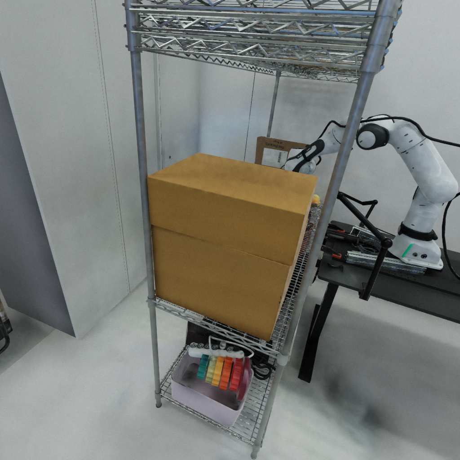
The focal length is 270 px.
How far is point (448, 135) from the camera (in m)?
1.56
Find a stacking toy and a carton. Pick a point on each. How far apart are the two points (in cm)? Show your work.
Stacking toy: at (237, 374), depth ≈ 113.8 cm
Carton: at (218, 205), depth ≈ 71.2 cm
Difference in the image plane ≈ 68.0 cm
Depth difference = 113.8 - 71.2 = 42.6 cm
Distance = sqrt(difference in the image plane^2 + depth difference^2) = sqrt(68.0^2 + 42.6^2) = 80.2 cm
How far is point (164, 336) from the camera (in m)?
1.67
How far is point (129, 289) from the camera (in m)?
1.94
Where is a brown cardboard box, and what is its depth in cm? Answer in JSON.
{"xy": [259, 298], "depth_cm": 80.5}
